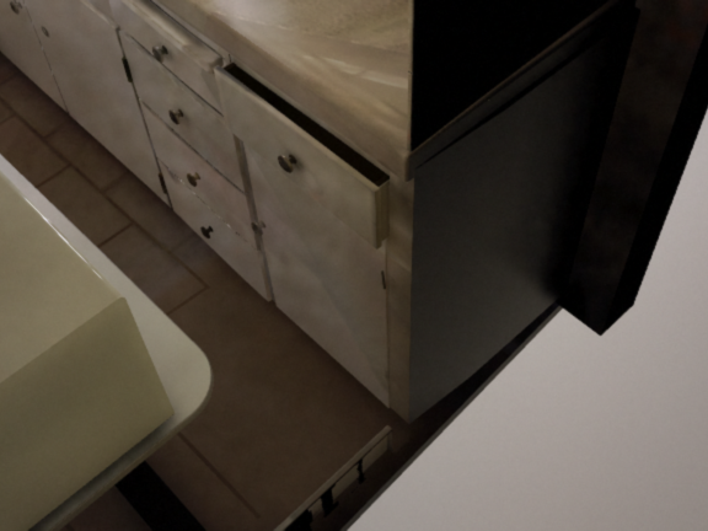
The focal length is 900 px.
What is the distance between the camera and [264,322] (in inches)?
89.87

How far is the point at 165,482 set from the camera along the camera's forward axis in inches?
80.18

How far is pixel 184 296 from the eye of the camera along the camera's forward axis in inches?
92.11

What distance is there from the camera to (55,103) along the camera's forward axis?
279.5 centimetres

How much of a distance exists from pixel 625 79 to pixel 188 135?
90.8 centimetres

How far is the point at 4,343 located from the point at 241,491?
110.0cm

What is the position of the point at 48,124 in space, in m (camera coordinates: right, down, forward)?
(-0.936, -0.431, 2.741)

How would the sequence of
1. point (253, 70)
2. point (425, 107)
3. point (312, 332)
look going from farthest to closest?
point (312, 332) > point (253, 70) > point (425, 107)

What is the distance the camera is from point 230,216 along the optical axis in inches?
81.03

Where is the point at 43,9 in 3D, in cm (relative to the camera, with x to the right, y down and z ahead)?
(-78.3, -64.6, 225.5)

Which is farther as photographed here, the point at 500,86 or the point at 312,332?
the point at 312,332

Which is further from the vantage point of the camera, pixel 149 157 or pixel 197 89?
pixel 149 157

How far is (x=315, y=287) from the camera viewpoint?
1.925 metres

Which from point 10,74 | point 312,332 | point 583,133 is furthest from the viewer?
point 10,74

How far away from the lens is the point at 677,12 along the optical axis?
1.492 meters

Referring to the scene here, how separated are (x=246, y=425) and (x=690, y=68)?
1228mm

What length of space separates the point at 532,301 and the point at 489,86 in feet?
2.700

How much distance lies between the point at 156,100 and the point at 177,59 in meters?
0.268

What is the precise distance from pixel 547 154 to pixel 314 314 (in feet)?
2.202

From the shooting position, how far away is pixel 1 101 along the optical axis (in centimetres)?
281.2

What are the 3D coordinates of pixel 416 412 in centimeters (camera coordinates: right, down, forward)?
(13.6, 32.3, 198.6)

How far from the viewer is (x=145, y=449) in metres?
1.269

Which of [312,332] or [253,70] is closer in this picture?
[253,70]
